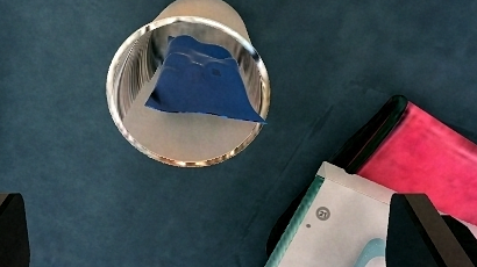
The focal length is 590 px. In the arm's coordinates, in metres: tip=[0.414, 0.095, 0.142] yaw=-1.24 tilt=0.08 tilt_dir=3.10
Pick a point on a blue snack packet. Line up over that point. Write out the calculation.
Blue snack packet: at (196, 66)
Spot straight below the gripper: (227, 10)
Offset right in the picture ≈ -0.014 m
Offset up in the picture ≈ -0.014 m
Picture right, in the arm's axes = (cos(yaw), sin(yaw)) = (cos(-1.24), sin(-1.24)) = (0.325, -0.946)
Picture up, in the arm's axes = (-sin(yaw), cos(yaw)) = (0.946, 0.325)
Move = offset right × picture right + offset up × picture up = -0.014 × (0.325, -0.946) + (-0.014) × (0.946, 0.325) = (-0.018, 0.009) m
Goal = tip + move = (0.414, 0.095) + (-0.018, 0.009) = (0.396, 0.104) m
Distance to move = √((-0.018)² + 0.009²) = 0.02012 m
Lined up already (within 0.02 m)? 0.02012 ≥ 0.02, so no
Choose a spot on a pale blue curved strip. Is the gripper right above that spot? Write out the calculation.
Pale blue curved strip: at (376, 245)
Spot straight below the gripper: (227, 10)
Offset right in the picture ≈ 0.090 m
Offset up in the picture ≈ -0.138 m
Picture right, in the arm's axes = (cos(yaw), sin(yaw)) = (cos(-1.24), sin(-1.24)) = (0.325, -0.946)
Picture up, in the arm's axes = (-sin(yaw), cos(yaw)) = (0.946, 0.325)
Move = offset right × picture right + offset up × picture up = 0.090 × (0.325, -0.946) + (-0.138) × (0.946, 0.325) = (-0.101, -0.130) m
Goal = tip + move = (0.414, 0.095) + (-0.101, -0.130) = (0.313, -0.035) m
Distance to move = √((-0.101)² + (-0.130)²) = 0.165 m
Lined up (within 0.02 m)? 0.165 ≥ 0.02, so no
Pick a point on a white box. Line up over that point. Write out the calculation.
White box: at (332, 210)
Spot straight below the gripper: (227, 10)
Offset right in the picture ≈ 0.063 m
Offset up in the picture ≈ -0.120 m
Picture right, in the arm's axes = (cos(yaw), sin(yaw)) = (cos(-1.24), sin(-1.24)) = (0.325, -0.946)
Picture up, in the arm's axes = (-sin(yaw), cos(yaw)) = (0.946, 0.325)
Move = offset right × picture right + offset up × picture up = 0.063 × (0.325, -0.946) + (-0.120) × (0.946, 0.325) = (-0.093, -0.099) m
Goal = tip + move = (0.414, 0.095) + (-0.093, -0.099) = (0.321, -0.004) m
Distance to move = √((-0.093)² + (-0.099)²) = 0.136 m
Lined up already (within 0.02 m)? 0.136 ≥ 0.02, so no
